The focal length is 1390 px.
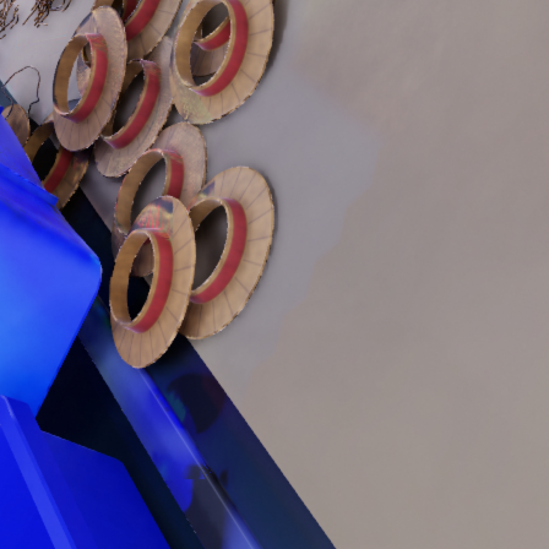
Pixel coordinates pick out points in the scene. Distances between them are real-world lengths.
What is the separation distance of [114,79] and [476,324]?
53.3 cm

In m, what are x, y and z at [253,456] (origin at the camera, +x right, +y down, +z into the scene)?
(-0.014, 0.120, 0.919)

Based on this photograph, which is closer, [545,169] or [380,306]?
[545,169]

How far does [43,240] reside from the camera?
1076mm

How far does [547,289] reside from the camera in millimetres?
748

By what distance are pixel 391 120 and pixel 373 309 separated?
0.436 ft

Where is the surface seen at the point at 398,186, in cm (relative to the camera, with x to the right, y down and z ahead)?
(7.9, -5.6, 88.4)

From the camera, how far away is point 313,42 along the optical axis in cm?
102.5

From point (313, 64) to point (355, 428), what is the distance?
0.302m

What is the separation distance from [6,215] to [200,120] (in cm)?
17.1

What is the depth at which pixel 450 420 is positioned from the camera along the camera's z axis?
2.547 feet

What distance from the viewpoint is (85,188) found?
1261 mm

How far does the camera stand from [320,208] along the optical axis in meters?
0.947

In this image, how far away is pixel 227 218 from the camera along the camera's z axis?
3.419 ft

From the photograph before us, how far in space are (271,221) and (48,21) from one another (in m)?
0.583

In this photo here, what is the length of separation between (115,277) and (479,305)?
388 mm

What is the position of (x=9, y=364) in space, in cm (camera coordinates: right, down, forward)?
(-20.7, 7.0, 109.3)

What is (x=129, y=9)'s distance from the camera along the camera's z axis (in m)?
1.281

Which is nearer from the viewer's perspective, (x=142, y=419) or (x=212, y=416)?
(x=212, y=416)

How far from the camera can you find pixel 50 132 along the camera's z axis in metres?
1.338

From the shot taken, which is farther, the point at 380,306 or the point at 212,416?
the point at 212,416

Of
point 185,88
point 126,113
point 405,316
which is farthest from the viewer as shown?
point 126,113

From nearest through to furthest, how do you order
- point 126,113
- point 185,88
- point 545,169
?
point 545,169, point 185,88, point 126,113
